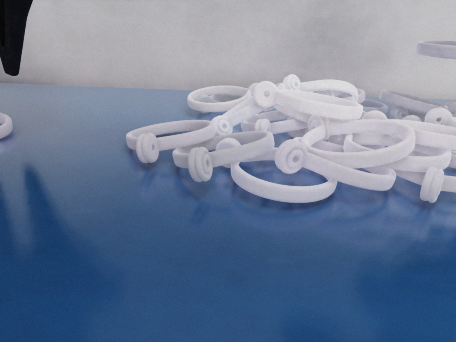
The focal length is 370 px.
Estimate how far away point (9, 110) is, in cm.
24.5
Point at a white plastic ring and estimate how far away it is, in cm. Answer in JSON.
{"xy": [203, 163], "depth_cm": 13.2}
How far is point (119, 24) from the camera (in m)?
0.323
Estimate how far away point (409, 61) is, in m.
0.329
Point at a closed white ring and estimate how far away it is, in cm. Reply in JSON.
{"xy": [316, 104], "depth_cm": 16.3}
